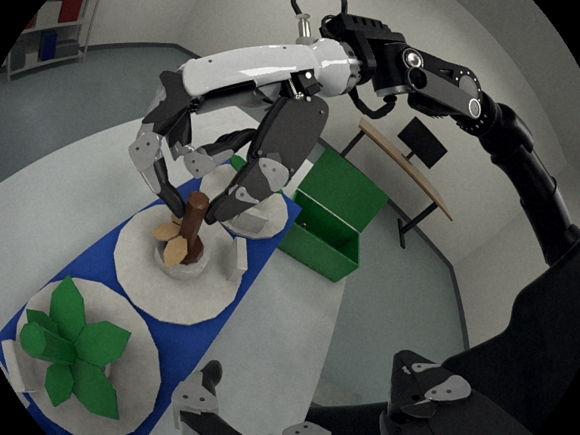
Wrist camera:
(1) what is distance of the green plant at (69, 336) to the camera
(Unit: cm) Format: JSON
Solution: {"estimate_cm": 6.1}
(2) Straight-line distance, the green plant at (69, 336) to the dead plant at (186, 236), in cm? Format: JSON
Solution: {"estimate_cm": 9.4}
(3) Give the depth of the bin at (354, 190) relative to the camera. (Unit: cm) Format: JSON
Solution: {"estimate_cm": 42.8}
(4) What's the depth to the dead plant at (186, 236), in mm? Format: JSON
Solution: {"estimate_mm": 128}
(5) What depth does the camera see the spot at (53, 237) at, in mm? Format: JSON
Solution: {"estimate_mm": 179}
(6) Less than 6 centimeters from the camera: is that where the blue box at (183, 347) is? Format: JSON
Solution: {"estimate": false}
